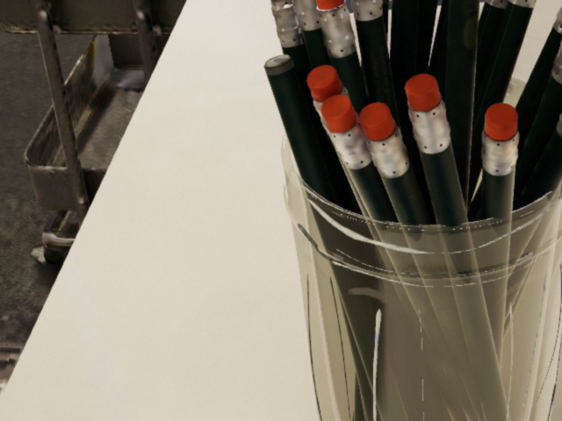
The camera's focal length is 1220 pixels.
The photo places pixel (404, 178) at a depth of 27.6 centimeters.
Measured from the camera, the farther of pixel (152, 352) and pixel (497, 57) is pixel (152, 352).
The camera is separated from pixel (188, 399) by 44.9 centimeters.
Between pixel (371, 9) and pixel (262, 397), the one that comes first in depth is pixel (371, 9).
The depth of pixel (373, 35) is 31.2 centimeters.
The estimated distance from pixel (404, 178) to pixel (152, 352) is 21.9 centimeters.
